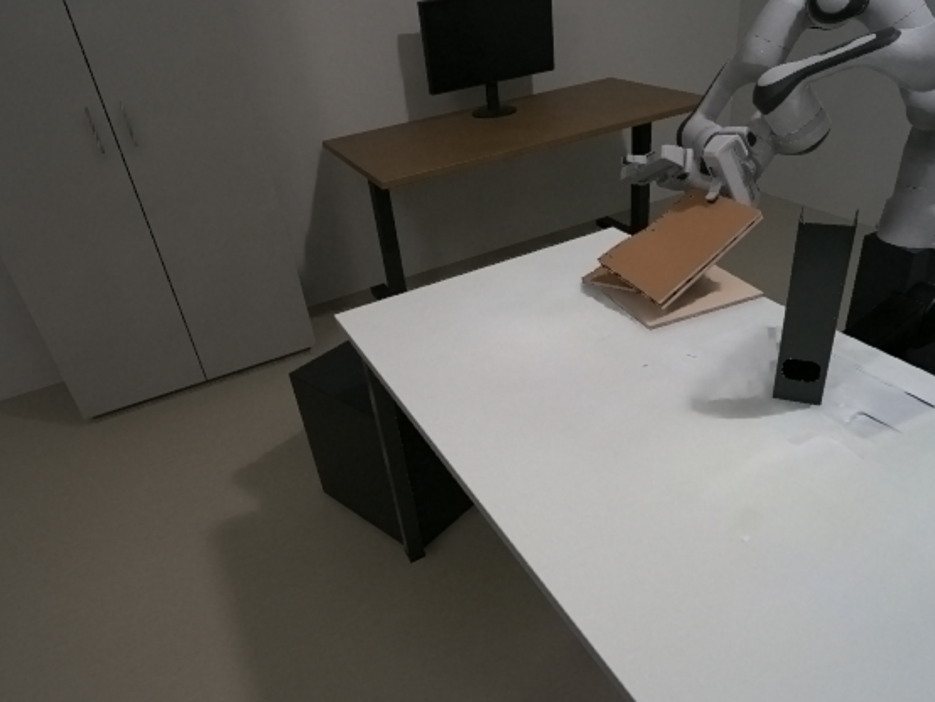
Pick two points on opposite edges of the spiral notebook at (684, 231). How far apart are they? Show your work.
True size ≈ 26.7 cm
Edge pixels: (628, 281), (725, 197)
Apparent size = √((725 − 628)² + (281 − 197)²) = 128 px
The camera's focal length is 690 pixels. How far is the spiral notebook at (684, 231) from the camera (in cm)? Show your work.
Distance from the camera = focal length × true size ÷ apparent size = 690 × 26.7 ÷ 128 = 143.9 cm
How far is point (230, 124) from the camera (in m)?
2.343
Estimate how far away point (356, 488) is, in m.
1.958
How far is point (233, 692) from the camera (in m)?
1.600
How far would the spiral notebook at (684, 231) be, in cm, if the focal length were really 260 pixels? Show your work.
Distance from the camera = focal length × true size ÷ apparent size = 260 × 26.7 ÷ 128 = 54.2 cm
